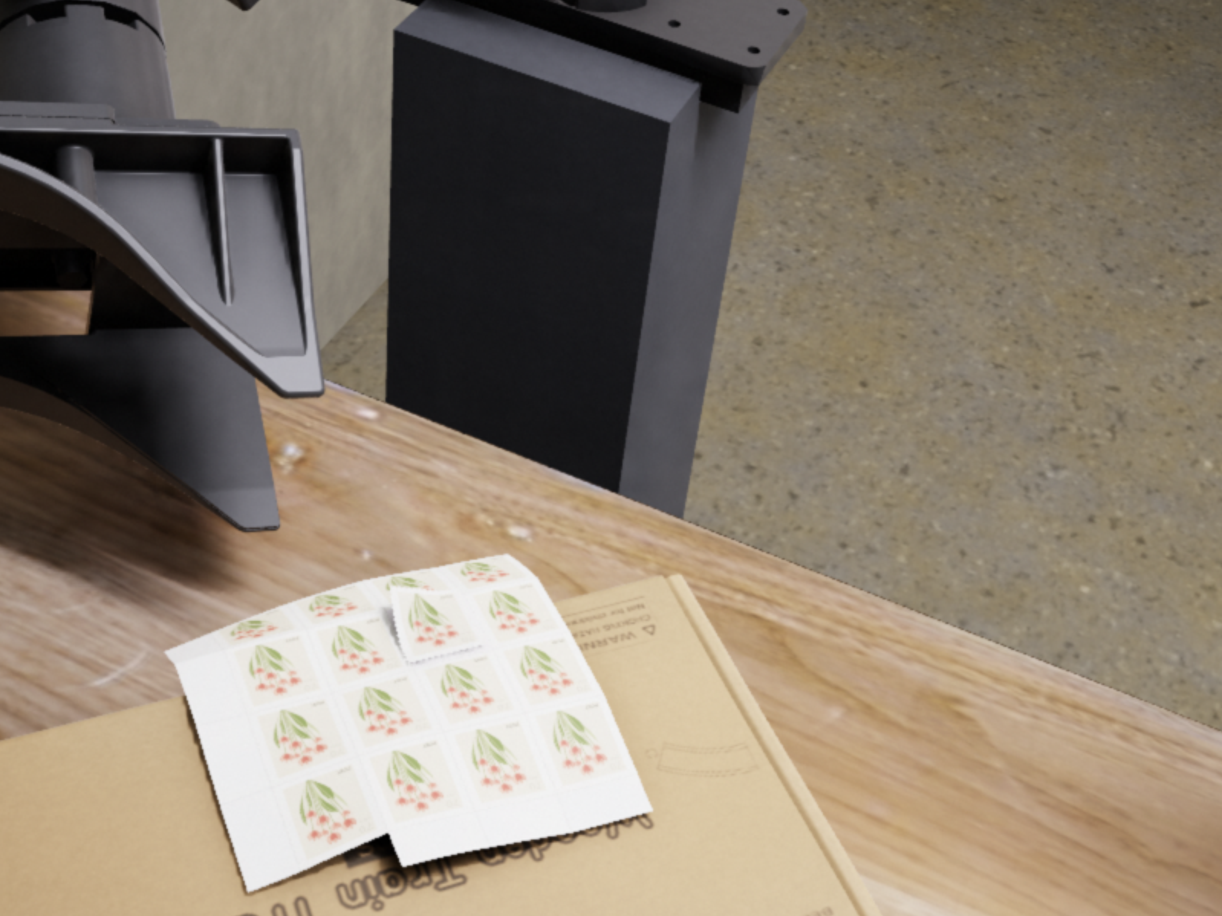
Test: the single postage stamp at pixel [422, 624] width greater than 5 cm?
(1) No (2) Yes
1
